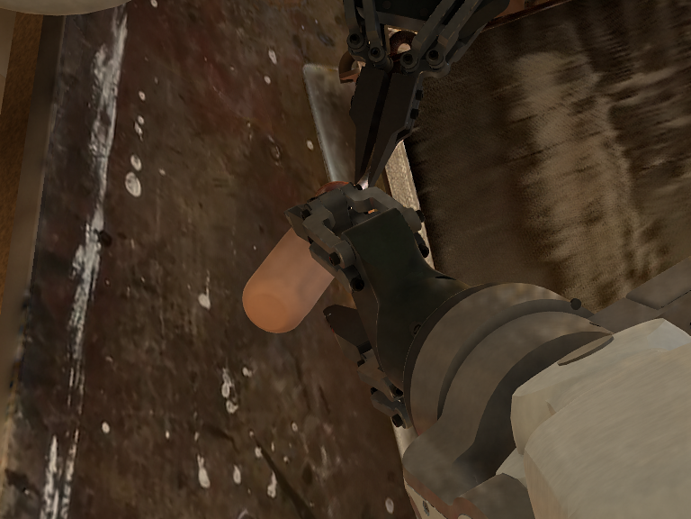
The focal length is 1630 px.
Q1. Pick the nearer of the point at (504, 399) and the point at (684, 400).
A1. point at (684, 400)

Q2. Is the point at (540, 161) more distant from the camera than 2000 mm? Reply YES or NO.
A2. NO.

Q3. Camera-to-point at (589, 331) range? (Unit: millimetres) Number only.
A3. 535

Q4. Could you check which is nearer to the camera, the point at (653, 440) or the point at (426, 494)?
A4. point at (653, 440)

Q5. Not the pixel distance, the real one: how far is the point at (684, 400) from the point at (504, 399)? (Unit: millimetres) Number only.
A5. 192

